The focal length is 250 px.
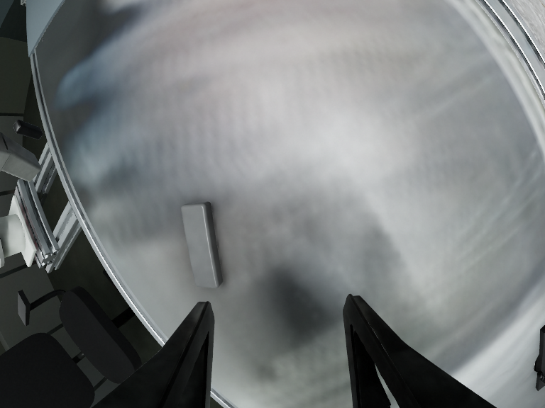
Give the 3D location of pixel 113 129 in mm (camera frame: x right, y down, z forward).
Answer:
(-166, -78, 214)

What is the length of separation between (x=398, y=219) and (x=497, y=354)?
0.771ft

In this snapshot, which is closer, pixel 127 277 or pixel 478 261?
pixel 478 261

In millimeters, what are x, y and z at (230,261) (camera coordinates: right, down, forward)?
(-36, 50, 207)

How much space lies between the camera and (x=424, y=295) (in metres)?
0.17

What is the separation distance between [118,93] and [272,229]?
212 millimetres

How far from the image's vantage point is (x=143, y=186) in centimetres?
21.5

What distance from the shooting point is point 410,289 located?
6.95 inches

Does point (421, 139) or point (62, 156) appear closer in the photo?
point (421, 139)

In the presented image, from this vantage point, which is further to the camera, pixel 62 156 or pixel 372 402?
pixel 62 156

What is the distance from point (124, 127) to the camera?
210 millimetres

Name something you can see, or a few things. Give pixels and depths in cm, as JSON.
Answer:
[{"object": "grey block", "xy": [201, 219], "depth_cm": 19.0}]

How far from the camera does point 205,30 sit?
176mm

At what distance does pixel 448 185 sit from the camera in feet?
0.52

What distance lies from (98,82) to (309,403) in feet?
1.47

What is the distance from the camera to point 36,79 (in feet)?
0.82

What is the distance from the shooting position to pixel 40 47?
0.23 meters

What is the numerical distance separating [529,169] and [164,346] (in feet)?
0.93
